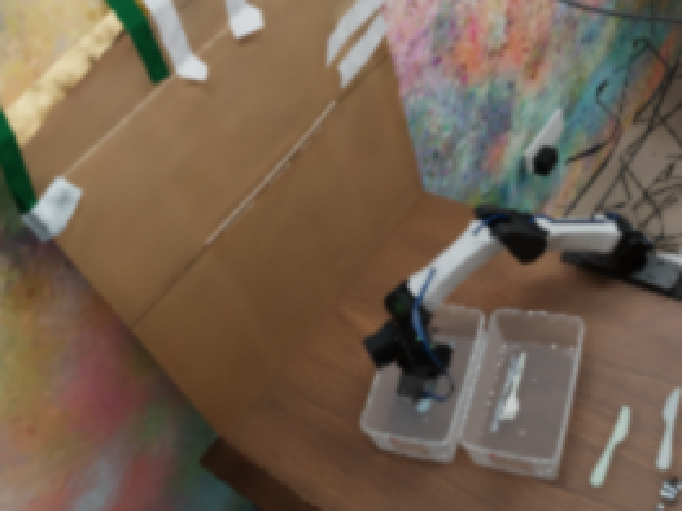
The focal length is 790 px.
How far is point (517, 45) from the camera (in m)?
2.17
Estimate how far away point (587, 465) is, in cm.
144.1
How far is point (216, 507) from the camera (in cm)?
180.8
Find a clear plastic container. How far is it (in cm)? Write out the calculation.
Position in the image: (506, 335)
Endpoints: (505, 469), (537, 311)
Size in pixels = √((537 - 505)² + (469 - 311)²) = 161 px
Physical size ≈ 32.5 cm
Distance = focal length × physical size / size in pixels = 790 × 32.5 / 161 = 159.5 cm
